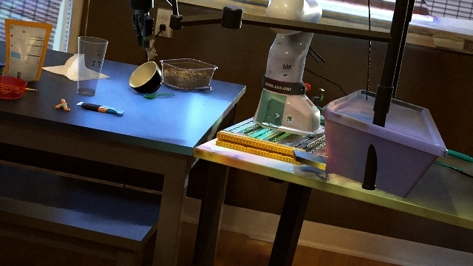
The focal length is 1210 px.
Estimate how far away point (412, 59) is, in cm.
476.1
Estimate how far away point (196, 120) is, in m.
3.672
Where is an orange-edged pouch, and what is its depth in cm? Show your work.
Pixel: (26, 64)
Endpoints: (6, 48), (45, 53)
Apparent span = sqrt((45 - 6)**2 + (53 - 48)**2) = 39 px
True span ~ 12.4 cm
Depth = focal length * true span / apparent span = 1210 * 12.4 / 39 = 384.7 cm
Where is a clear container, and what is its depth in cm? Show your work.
Pixel: (188, 80)
Endpoints: (162, 73), (212, 73)
Apparent span = 212 - 162 = 50 px
True span ~ 17.1 cm
Depth = focal length * true span / apparent span = 1210 * 17.1 / 50 = 413.8 cm
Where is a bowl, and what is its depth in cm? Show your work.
Pixel: (148, 80)
Endpoints: (135, 90), (158, 67)
Apparent span = sqrt((158 - 135)**2 + (90 - 67)**2) = 33 px
True span ~ 10.5 cm
Depth = focal length * true span / apparent span = 1210 * 10.5 / 33 = 385.0 cm
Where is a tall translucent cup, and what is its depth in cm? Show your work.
Pixel: (91, 70)
Endpoints: (91, 96), (92, 37)
Apparent span = sqrt((92 - 91)**2 + (96 - 37)**2) = 59 px
True span ~ 18.9 cm
Depth = focal length * true span / apparent span = 1210 * 18.9 / 59 = 387.6 cm
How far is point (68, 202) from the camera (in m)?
3.577
